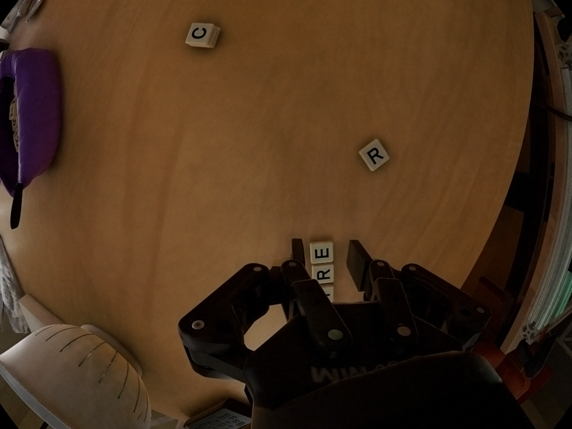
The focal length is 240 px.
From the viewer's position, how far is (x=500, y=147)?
0.16 metres

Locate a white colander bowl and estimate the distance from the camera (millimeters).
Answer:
[101, 397], 135 millimeters

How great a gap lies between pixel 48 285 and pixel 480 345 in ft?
4.78

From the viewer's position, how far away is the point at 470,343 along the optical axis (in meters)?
0.07

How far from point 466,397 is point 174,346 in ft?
0.97

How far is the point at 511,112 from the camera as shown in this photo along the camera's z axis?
15.1cm

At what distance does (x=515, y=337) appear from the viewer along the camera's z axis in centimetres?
25.2

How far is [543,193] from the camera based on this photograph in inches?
8.57

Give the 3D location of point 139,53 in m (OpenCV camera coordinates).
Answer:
(-0.127, -0.139, 0.143)

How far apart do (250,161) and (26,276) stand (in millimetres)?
447

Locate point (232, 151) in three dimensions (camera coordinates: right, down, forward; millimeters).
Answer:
(-41, -47, 170)

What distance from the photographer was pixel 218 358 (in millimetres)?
70

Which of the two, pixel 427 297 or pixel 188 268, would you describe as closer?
pixel 427 297

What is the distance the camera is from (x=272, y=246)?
19.2 centimetres

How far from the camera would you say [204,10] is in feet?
0.44

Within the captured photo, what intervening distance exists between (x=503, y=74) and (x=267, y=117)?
9.99 inches

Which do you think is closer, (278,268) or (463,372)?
(463,372)

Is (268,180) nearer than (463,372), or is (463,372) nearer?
(463,372)
